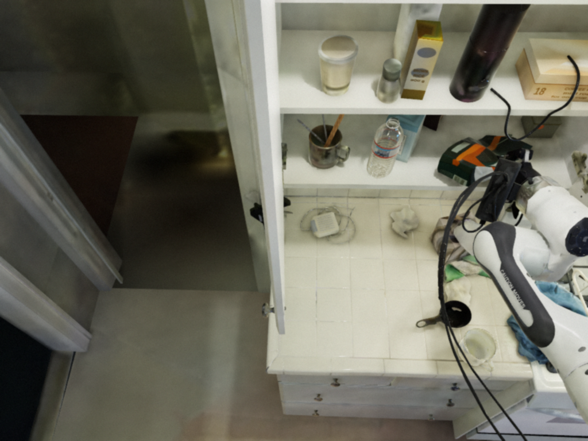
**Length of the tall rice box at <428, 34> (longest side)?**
0.158 m

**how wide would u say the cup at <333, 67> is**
0.071 m

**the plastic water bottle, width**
0.063 m

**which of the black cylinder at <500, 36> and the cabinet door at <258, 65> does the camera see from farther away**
The black cylinder

